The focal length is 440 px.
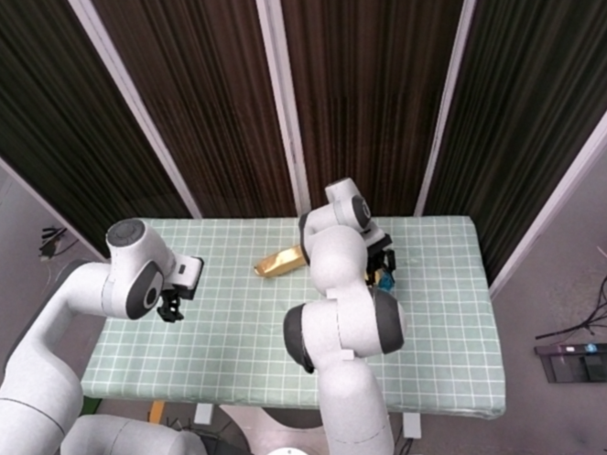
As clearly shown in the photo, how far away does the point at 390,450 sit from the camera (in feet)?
2.380

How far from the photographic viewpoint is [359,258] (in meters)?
0.793

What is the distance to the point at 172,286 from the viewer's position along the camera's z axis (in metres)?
0.907

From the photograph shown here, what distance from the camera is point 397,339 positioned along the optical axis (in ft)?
2.350

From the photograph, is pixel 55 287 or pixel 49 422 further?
pixel 55 287

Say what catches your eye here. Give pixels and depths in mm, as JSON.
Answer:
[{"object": "golden snack package", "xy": [276, 263], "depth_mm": 1399}]

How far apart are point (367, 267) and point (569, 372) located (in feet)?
4.192

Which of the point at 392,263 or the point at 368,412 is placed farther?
the point at 392,263

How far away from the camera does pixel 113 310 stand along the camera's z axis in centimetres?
78.3

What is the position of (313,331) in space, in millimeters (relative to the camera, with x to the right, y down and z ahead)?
(17, 176, 736)

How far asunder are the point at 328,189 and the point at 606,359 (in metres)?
1.621

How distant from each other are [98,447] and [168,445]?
0.125 m

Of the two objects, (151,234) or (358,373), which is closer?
(358,373)

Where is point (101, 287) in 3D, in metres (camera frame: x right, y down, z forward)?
(-0.357, 0.106, 0.780)

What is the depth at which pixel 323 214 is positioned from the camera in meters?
1.085

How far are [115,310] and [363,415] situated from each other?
460 millimetres

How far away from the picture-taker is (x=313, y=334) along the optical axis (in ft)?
2.412

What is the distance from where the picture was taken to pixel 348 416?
676mm
